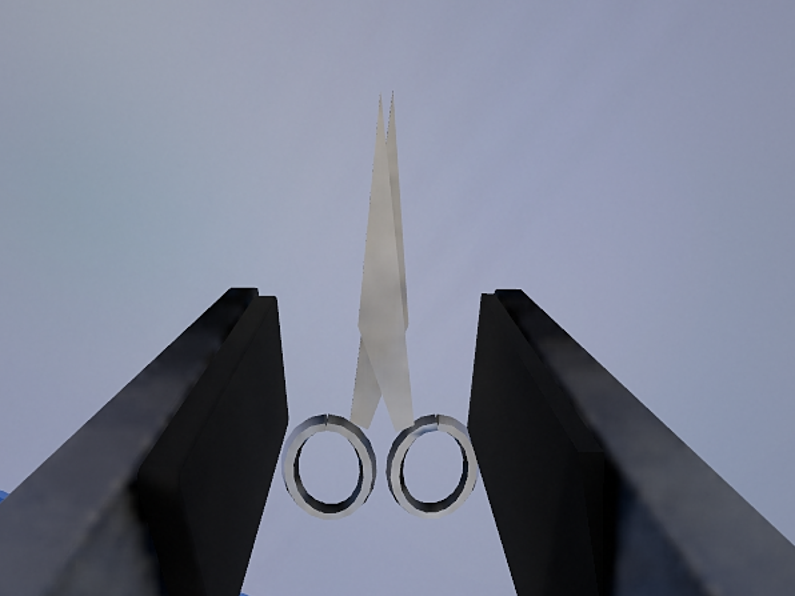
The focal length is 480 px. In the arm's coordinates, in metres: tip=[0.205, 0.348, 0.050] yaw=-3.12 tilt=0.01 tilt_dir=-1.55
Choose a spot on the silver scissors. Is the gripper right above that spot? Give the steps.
Silver scissors: pixel (382, 228)
Going straight down, the gripper lands at: (376, 321)
Gap right in the image ≈ 0.000 m
Gap up in the image ≈ 0.017 m
Image right, in the arm's axes = (cos(yaw), sin(yaw)) = (cos(-3.12), sin(-3.12)) = (-1.000, -0.022)
Image up, in the arm's axes = (-sin(yaw), cos(yaw)) = (0.022, -1.000)
Move = gap right · image right + gap up · image up = 0.000 · (-1.000, -0.022) + 0.017 · (0.022, -1.000) = (0.000, -0.017) m
Goal = tip + move = (0.205, 0.348) + (0.000, -0.017) = (0.205, 0.331) m
Distance to move = √(0.000² + (-0.017)²) = 0.017 m
Lined up (within 0.02 m)? 0.017 < 0.02, so yes
